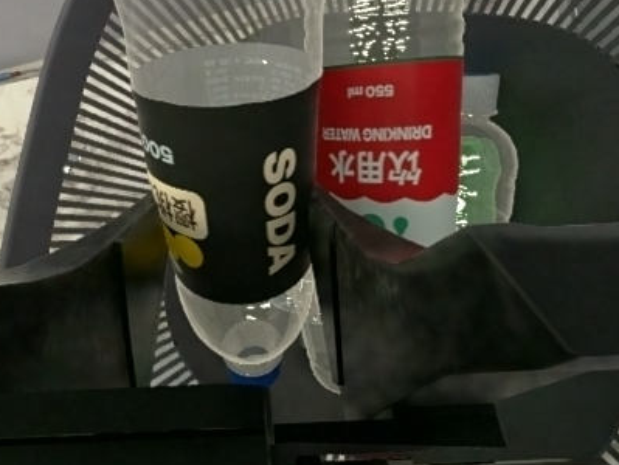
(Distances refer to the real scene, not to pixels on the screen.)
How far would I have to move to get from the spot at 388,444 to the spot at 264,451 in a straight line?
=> Looks like 2.1 in.
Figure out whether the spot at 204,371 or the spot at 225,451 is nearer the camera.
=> It's the spot at 225,451.
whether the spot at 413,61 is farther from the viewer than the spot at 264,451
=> yes
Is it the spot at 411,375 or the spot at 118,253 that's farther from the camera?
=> The spot at 118,253 is the farther one.
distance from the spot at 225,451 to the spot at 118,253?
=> Roughly 3.0 in.
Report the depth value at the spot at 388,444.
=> The spot at 388,444 sits about 3.1 in away.
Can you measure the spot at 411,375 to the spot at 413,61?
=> I get 4.5 in.
